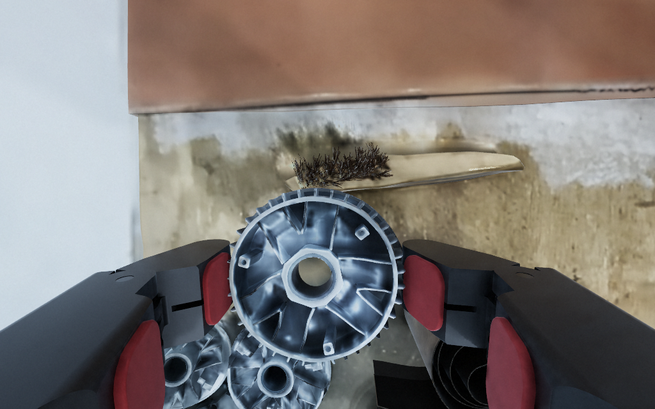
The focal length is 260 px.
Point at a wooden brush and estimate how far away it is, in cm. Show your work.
Position in the image: (373, 167)
Opposite edges: (295, 171), (507, 154)
Apparent span = √((507 − 295)² + (171 − 154)²) = 213 px
True span ≈ 19.2 cm
Distance from the camera = focal length × true span ÷ apparent span = 260 × 19.2 ÷ 213 = 23.4 cm
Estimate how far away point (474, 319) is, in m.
0.118
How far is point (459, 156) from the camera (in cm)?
23.7
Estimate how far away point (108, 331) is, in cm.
7.1
